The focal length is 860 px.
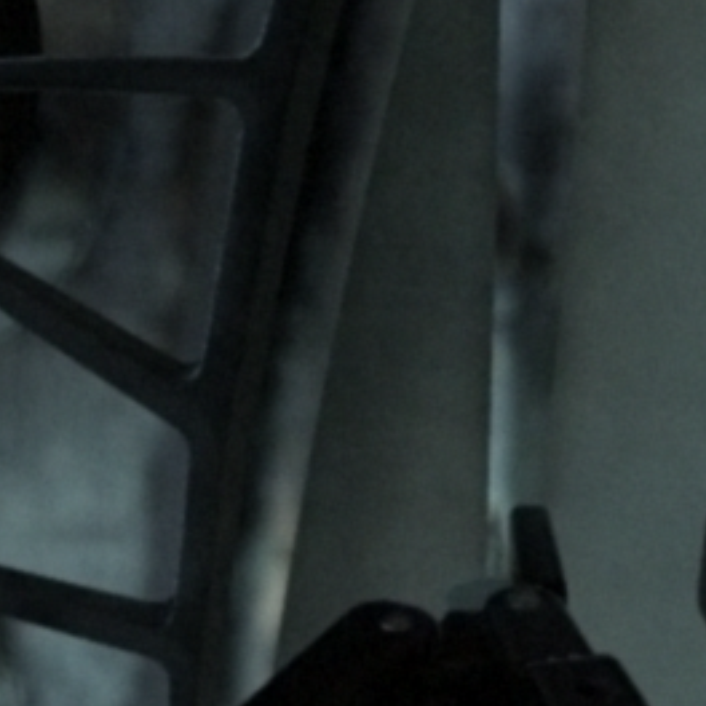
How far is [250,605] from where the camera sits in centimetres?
22.8

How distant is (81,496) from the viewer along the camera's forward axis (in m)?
0.280

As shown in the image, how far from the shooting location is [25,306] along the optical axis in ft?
0.576

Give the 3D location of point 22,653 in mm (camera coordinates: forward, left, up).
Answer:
(306, 132, -111)

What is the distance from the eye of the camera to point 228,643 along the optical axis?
0.233 meters

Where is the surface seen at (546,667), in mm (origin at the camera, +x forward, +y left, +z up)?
(92, -22, -36)

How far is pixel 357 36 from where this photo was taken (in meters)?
0.181

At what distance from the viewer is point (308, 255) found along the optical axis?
197mm

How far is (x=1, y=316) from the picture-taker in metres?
0.257

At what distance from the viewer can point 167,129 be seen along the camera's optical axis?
0.240 m
